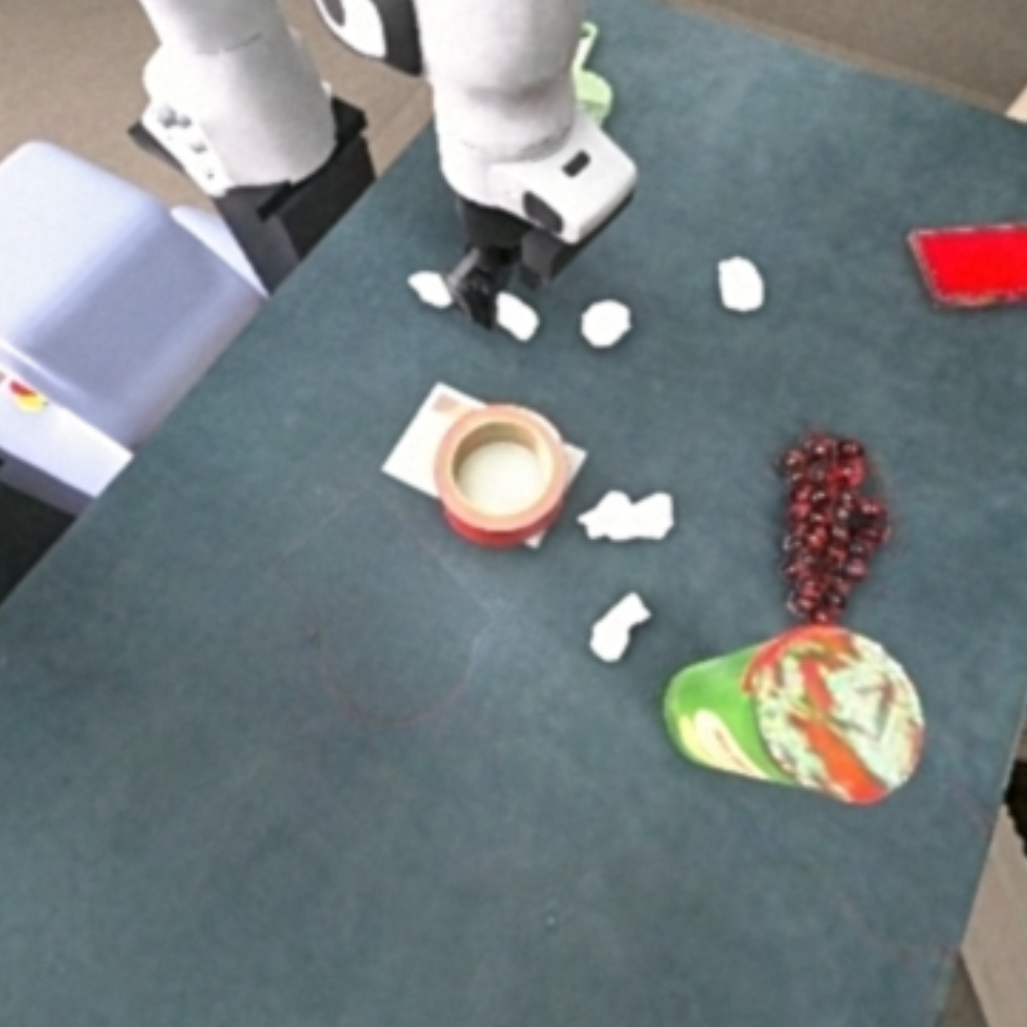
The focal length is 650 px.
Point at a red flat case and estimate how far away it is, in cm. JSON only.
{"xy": [957, 278], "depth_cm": 60.3}
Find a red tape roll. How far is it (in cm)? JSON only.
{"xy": [497, 423], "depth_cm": 52.8}
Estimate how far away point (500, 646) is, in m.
0.50
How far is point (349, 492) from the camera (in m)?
0.55
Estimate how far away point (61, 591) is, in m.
0.53
